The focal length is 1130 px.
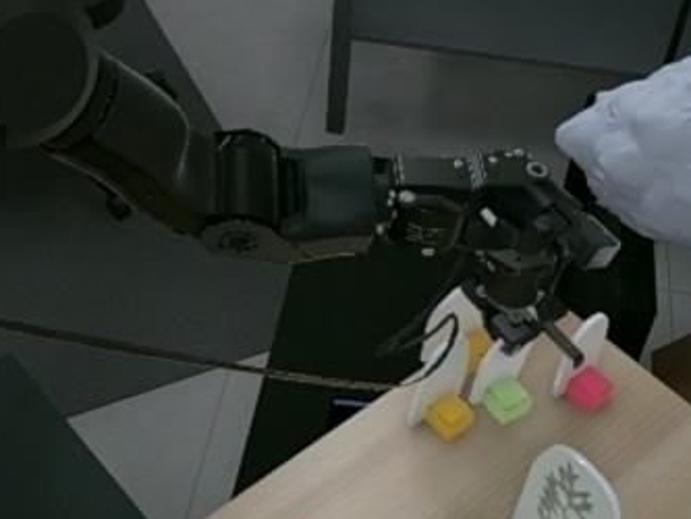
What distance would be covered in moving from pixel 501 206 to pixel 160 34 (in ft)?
6.631

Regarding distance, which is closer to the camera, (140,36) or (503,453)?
(503,453)

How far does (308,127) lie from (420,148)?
0.254 m

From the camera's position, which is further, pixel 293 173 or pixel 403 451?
pixel 403 451

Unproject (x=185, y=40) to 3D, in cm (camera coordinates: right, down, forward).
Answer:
(-38.6, -52.8, 271.5)

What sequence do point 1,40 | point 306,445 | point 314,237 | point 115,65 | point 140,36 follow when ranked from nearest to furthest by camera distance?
point 1,40
point 115,65
point 314,237
point 306,445
point 140,36

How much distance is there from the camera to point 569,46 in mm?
2326

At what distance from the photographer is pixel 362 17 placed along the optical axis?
235.6 cm

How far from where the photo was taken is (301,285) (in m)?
2.035

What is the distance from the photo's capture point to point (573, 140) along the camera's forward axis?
1.526 m

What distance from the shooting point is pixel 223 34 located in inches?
107.89

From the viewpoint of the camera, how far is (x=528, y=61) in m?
2.301

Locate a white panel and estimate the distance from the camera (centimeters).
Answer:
[496,385], 105.5 centimeters

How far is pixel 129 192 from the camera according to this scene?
2.477ft

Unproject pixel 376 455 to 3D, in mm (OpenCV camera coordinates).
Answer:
(28, 180, 1051)

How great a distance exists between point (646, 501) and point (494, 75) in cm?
177.9

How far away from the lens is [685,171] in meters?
1.444

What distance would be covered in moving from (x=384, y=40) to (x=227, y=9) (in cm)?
64.6
